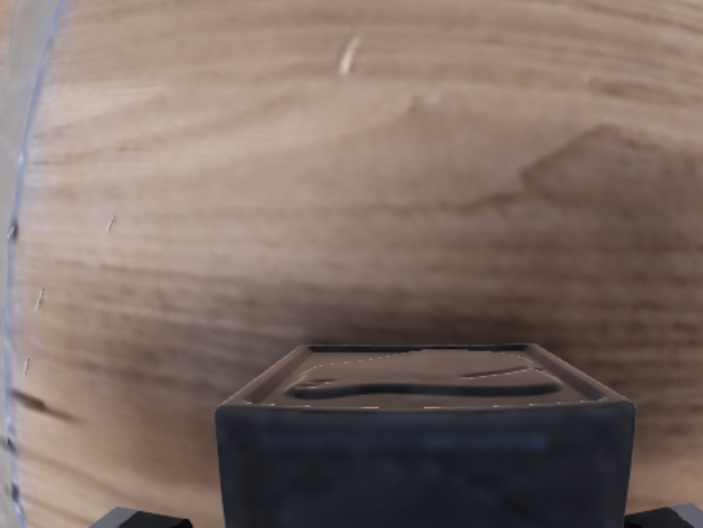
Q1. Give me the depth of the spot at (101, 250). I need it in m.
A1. Roughly 0.121m.

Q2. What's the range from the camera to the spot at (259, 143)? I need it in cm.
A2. Roughly 11.7cm.

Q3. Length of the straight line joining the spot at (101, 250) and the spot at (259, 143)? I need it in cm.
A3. Roughly 5.0cm.

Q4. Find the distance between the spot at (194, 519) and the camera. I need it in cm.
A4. Roughly 11.9cm.

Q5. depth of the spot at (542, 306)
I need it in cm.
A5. Roughly 11.0cm.

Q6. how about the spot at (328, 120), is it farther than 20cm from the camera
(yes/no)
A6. No.

